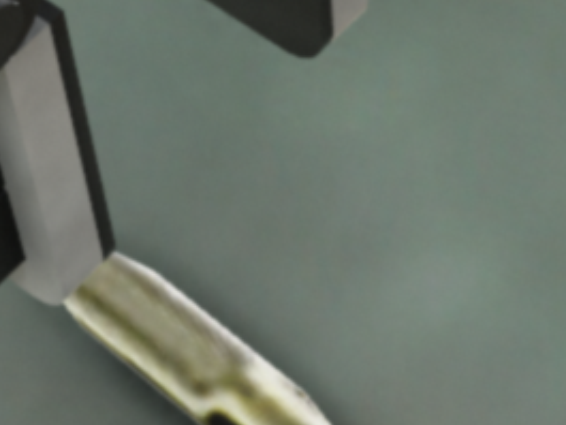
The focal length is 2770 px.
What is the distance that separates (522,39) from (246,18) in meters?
0.068

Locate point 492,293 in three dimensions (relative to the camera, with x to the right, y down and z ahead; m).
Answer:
(0.023, 0.009, 0.299)

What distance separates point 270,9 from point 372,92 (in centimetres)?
6.3

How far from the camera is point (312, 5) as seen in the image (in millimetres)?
248

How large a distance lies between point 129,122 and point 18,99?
0.327 feet

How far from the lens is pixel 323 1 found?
0.247 meters

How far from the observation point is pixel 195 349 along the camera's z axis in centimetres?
28.4

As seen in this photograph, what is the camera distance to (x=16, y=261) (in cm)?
23.7

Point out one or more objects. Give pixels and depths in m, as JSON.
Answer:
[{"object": "small screwdriver", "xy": [206, 389], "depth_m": 0.282}]

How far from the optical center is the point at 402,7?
0.322 m

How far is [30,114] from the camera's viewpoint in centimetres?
21.8

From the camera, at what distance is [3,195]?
22.9 centimetres

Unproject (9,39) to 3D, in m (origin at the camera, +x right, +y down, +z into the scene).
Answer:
(-0.020, -0.013, 0.205)

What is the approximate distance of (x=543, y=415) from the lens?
290mm
